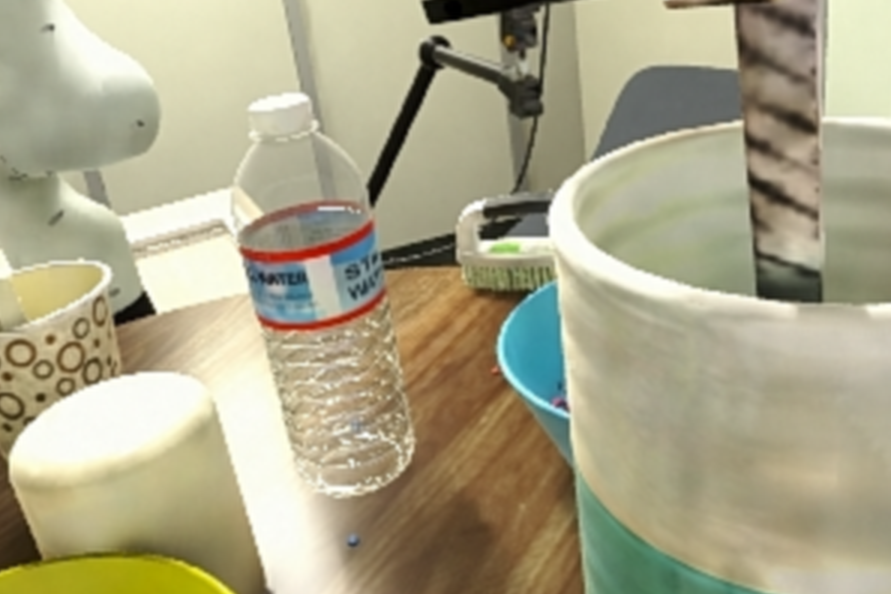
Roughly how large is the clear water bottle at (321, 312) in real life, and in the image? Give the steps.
Actual span ≈ 17.9 cm
Opposite edges: (285, 132), (358, 494)
Apparent span = √((358 − 285)² + (494 − 132)²) = 369 px
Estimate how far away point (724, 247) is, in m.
0.278
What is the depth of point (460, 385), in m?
0.513
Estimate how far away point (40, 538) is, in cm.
32.1
